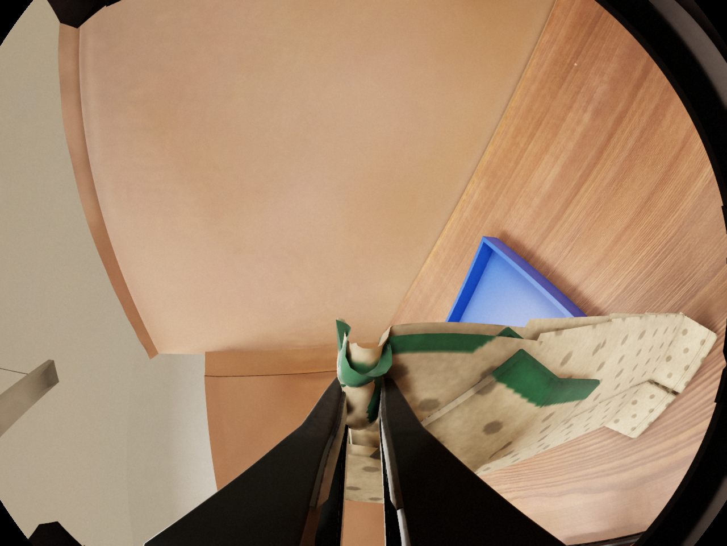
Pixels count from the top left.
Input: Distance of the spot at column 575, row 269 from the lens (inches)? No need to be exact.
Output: 14
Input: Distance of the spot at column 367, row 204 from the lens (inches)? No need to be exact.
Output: 23
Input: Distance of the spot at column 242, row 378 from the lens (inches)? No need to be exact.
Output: 32
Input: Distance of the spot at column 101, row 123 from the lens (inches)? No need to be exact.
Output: 12
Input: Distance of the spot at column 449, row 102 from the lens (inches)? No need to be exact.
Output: 17
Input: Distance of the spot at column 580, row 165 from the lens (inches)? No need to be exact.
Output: 13
